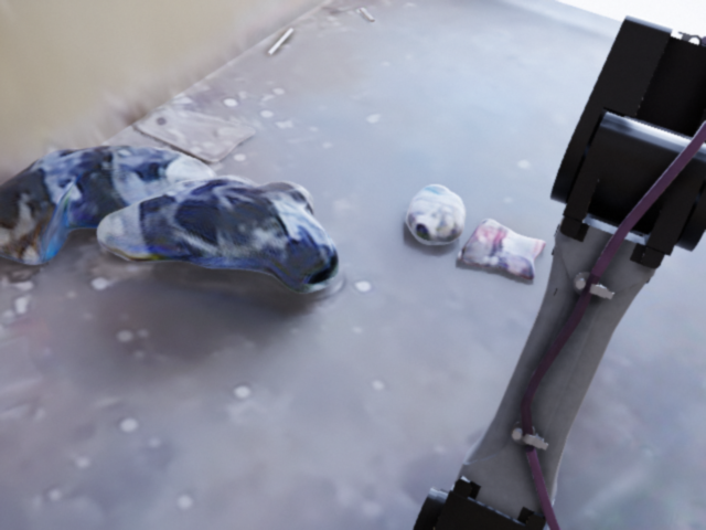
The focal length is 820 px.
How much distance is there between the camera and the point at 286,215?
35.05 inches

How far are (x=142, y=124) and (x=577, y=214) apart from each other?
0.78m

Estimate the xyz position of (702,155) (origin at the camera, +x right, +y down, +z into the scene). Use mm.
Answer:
(202, -64, 477)

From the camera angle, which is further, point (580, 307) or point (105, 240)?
point (105, 240)

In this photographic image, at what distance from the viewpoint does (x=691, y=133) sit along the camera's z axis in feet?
1.72

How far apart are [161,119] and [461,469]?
757 mm

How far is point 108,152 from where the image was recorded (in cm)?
94.4

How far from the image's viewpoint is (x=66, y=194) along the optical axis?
0.90 m

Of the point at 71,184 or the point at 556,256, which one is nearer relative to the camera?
the point at 556,256

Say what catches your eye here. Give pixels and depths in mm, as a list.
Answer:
- flat speckled rectangular sheet (193, 133): 1119 mm
- mottled dark blue bag (261, 222): 880 mm

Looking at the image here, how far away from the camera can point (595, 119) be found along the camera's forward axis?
0.49 metres

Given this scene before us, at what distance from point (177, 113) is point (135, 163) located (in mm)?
230

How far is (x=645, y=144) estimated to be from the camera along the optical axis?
48.2 cm

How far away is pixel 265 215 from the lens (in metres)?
0.88

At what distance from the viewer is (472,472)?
538 millimetres

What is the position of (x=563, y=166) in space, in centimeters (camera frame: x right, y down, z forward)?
(12.6, -5.9, 49.2)

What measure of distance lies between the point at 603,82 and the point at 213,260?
0.53 meters

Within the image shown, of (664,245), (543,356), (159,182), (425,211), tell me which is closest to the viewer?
(664,245)
